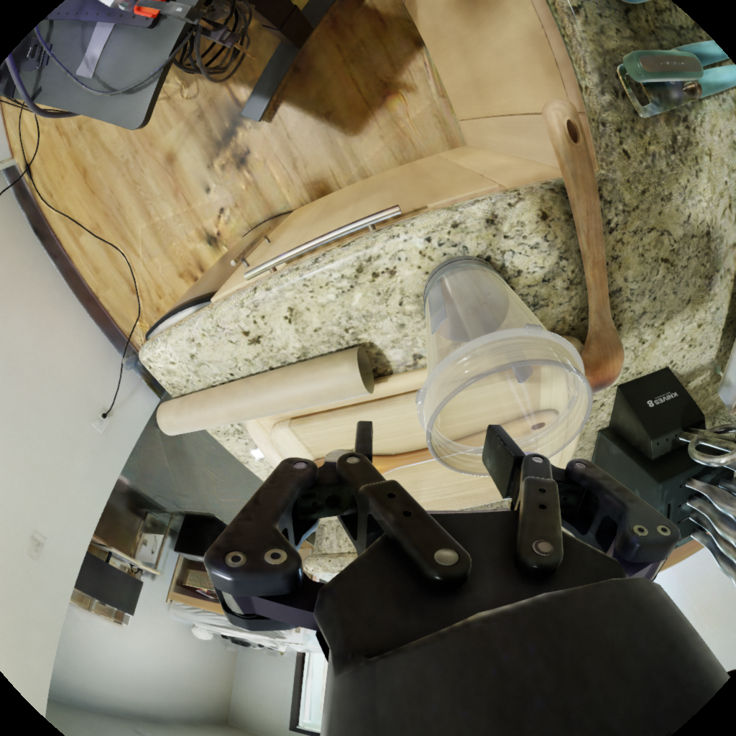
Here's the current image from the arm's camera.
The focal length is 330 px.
**Question:** How far is the cord at (170,57) from where the picture was taken? Roughly is fine.
**Answer:** Roughly 21 cm.

**Question:** Which of the wooden spoon at (563,134) and pixel (479,518) is at the front, depth-wise?
**Answer:** Pixel (479,518).

**Question:** If you measured straight from the tan tube at (296,389) to pixel (479,518) with a ruler, what would you get? Roughly is fine.
**Answer:** Roughly 25 cm.

**Question:** i need the depth for pixel (438,54)
Roughly is fine.
**Answer:** Roughly 54 cm.

**Question:** Length of the straight line joining the clear cup at (543,402) and the kitchen scissors at (729,442)? Roughly is fine.
**Answer:** Roughly 25 cm.

**Question:** what is distance of the kitchen scissors at (729,442) to the camera
Roughly is fine.
**Answer:** Roughly 18 cm.

